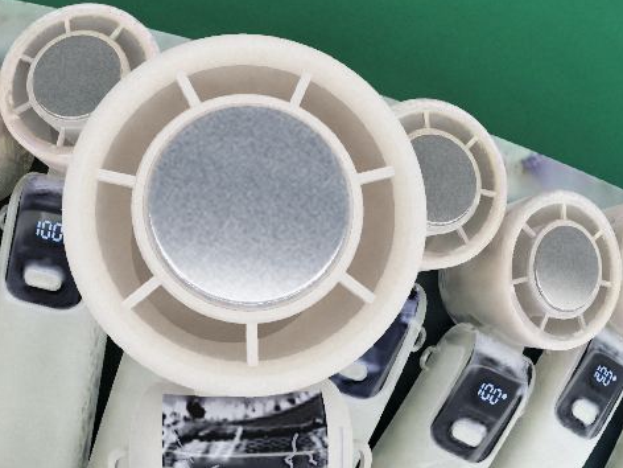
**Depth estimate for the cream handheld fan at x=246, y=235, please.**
76 mm

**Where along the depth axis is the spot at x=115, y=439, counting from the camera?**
166 mm

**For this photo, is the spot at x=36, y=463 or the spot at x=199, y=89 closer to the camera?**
the spot at x=199, y=89

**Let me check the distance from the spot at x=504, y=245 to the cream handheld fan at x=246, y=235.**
124 mm

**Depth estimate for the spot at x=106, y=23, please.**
163 mm

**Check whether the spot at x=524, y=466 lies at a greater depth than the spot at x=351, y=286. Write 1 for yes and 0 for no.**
1

